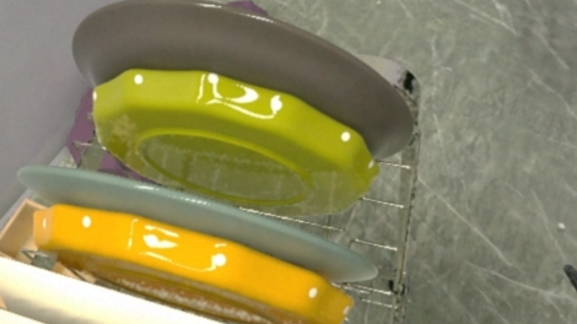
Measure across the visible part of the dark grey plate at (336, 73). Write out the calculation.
Actual span ≈ 20.1 cm
Edges: (77, 25), (409, 109)
Span in the image = √((409 - 77)² + (109 - 25)²) = 342 px
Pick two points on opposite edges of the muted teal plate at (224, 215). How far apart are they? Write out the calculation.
Actual span ≈ 19.4 cm
Edges: (18, 170), (377, 270)
Span in the image = √((377 - 18)² + (270 - 170)²) = 373 px
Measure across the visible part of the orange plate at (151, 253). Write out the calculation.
Actual span ≈ 17.8 cm
Edges: (34, 228), (348, 313)
Span in the image = √((348 - 34)² + (313 - 228)²) = 325 px
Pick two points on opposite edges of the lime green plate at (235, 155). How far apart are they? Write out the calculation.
Actual span ≈ 18.2 cm
Edges: (93, 103), (374, 181)
Span in the image = √((374 - 93)² + (181 - 103)²) = 292 px
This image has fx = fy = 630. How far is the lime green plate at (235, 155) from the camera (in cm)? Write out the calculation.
Depth = focal length · actual span / span in the image = 630 · 18.2 / 292 = 39.3 cm
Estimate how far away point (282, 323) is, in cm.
35.5
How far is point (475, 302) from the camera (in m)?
0.721
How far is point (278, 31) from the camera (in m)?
0.320
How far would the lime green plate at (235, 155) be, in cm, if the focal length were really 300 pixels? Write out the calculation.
Depth = focal length · actual span / span in the image = 300 · 18.2 / 292 = 18.7 cm
